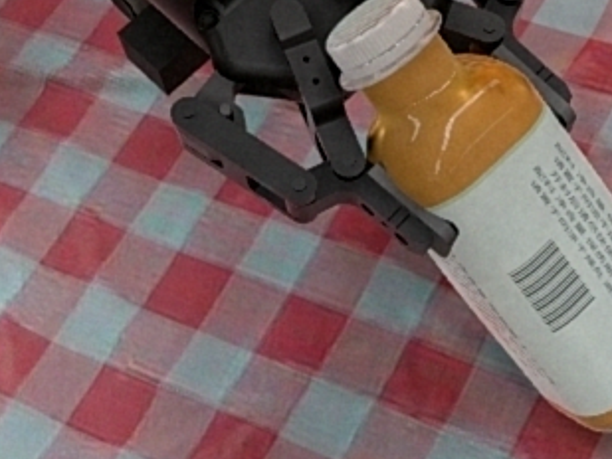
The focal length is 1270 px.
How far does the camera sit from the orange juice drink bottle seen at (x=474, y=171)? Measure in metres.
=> 0.422 metres.
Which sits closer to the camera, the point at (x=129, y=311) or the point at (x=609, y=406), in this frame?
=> The point at (x=609, y=406).
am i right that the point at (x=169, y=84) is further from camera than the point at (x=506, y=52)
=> Yep.
